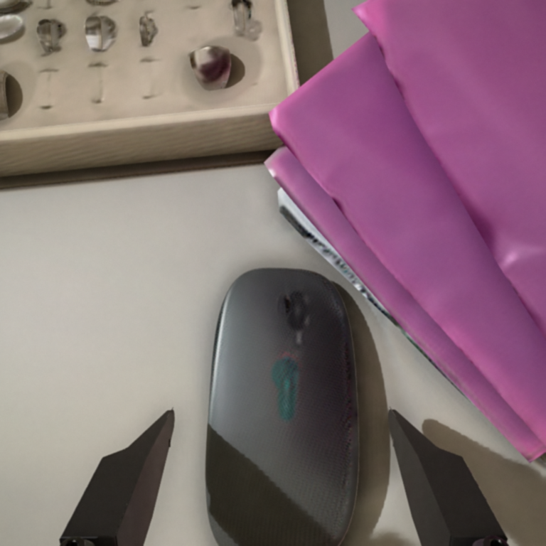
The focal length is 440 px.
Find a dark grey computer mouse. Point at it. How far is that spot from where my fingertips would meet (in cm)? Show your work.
Where the fingertips would meet: at (279, 408), depth: about 16.2 cm
Dark grey computer mouse: at (288, 414), depth: about 15.8 cm
Forward = object depth - fingertip depth = 15.8 - 16.2 = -0.4 cm
Right of the fingertips: about 0.3 cm
Down from the fingertips: about 0.1 cm
Distance = sqrt(forward^2 + right^2 + down^2) = sqrt((-0.4)^2 + 0.3^2 + 0.1^2) = 0.5 cm
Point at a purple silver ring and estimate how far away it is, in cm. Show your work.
Location: (205, 60)
Edge pixels: (210, 45), (210, 90)
Apparent span = 90 - 45 = 45 px
Real span: about 1.8 cm
Distance from the camera = focal length * real span / apparent span = 440 * 1.8 / 45 = 17.6 cm
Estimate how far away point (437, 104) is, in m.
0.120
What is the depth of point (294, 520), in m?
0.152
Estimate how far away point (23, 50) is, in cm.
19.6
